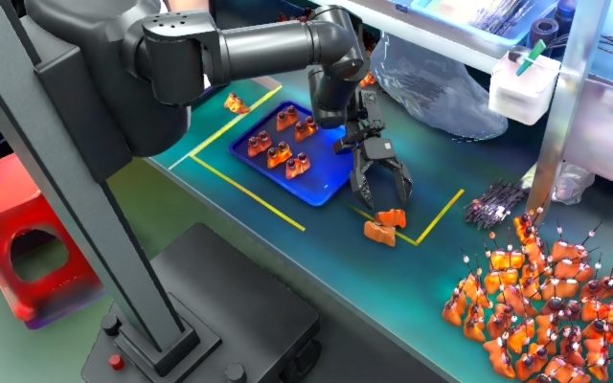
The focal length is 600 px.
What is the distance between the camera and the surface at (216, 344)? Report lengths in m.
1.73
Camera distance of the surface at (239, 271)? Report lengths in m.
1.91
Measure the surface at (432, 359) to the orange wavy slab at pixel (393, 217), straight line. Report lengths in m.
0.33
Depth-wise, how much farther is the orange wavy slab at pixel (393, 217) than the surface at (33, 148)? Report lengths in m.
0.30
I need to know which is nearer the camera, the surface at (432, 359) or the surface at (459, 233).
surface at (432, 359)
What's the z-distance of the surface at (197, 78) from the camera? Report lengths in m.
0.97
